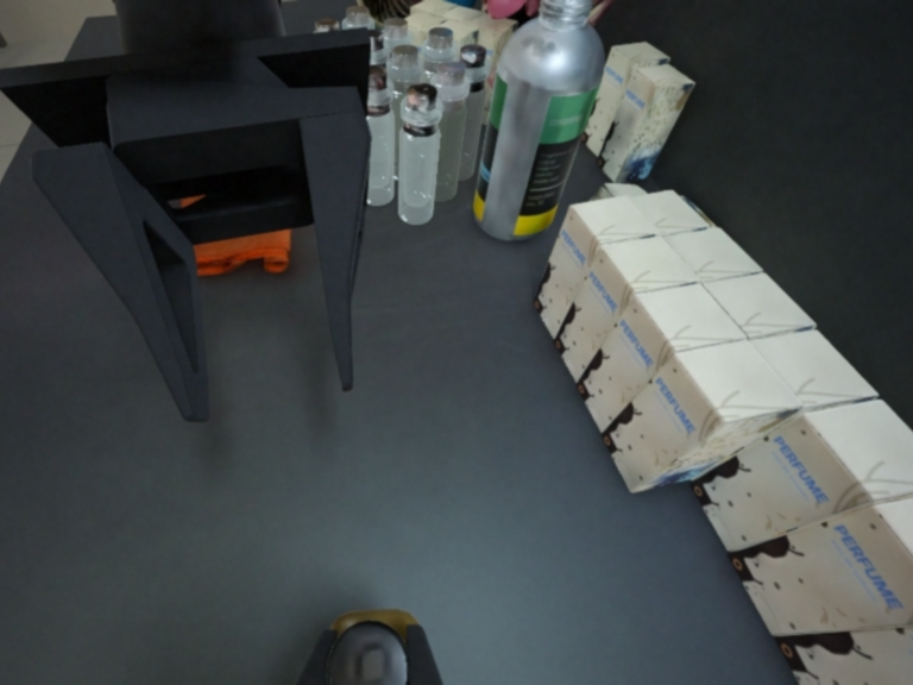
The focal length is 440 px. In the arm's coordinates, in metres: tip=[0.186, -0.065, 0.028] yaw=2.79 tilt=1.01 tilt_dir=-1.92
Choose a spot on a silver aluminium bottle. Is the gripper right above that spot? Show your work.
Silver aluminium bottle: pixel (522, 120)
Going straight down, the gripper lands at: (373, 646)
Offset right in the picture ≈ 0.092 m
Offset up in the picture ≈ 0.295 m
Picture right, in the arm's axes = (cos(yaw), sin(yaw)) = (cos(2.79), sin(2.79)) = (-0.939, 0.344)
Picture up, in the arm's axes = (-sin(yaw), cos(yaw)) = (-0.344, -0.939)
Move = offset right · picture right + offset up · picture up = 0.092 · (-0.939, 0.344) + 0.295 · (-0.344, -0.939) = (-0.188, -0.245) m
New position = tip + move = (0.186, -0.065) + (-0.188, -0.245) = (-0.002, -0.310) m
Distance to move = √((-0.188)² + (-0.245)²) = 0.309 m
Lined up (within 0.02 m)? 0.309 ≥ 0.02, so no
